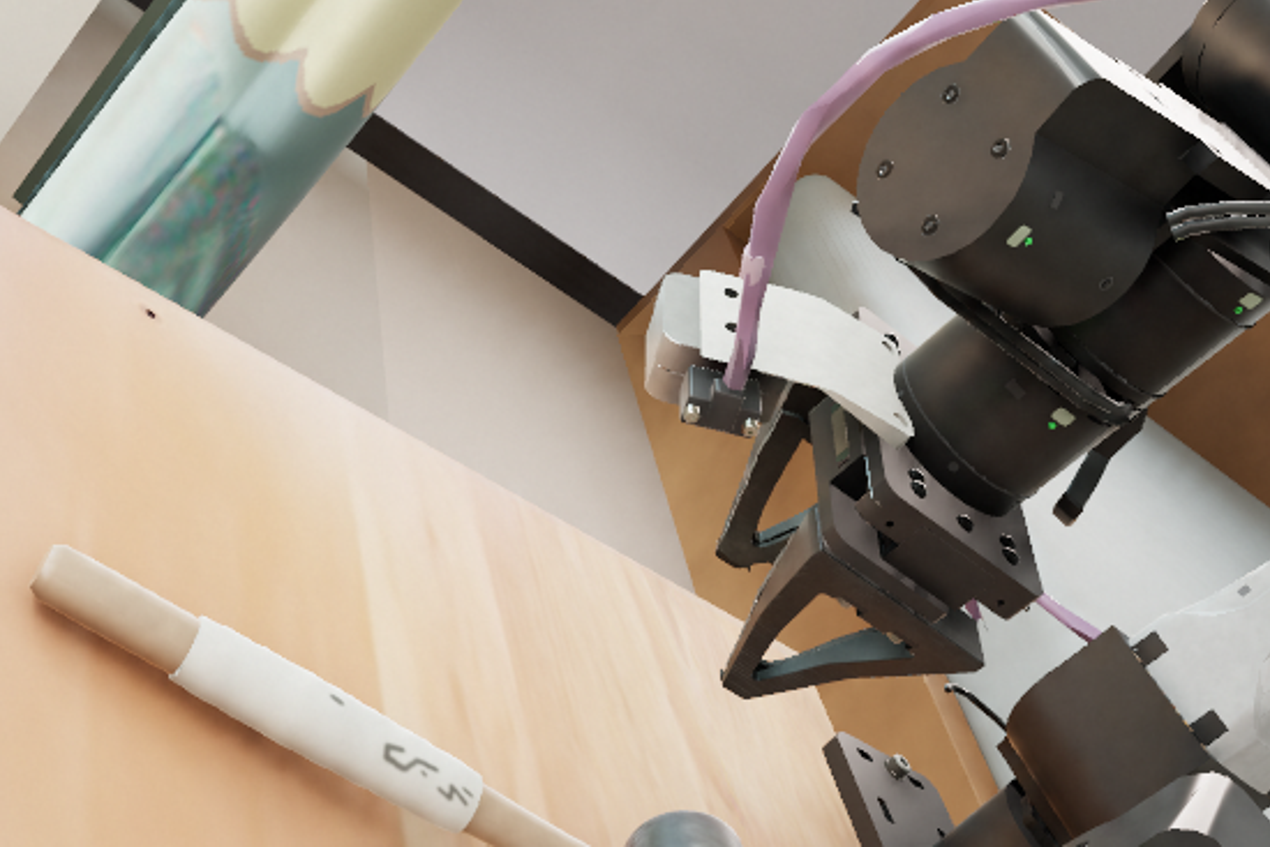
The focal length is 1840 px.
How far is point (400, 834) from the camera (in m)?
0.641
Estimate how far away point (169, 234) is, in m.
1.463
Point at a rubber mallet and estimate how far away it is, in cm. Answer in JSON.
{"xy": [111, 601], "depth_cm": 60.1}
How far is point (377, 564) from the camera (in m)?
0.770
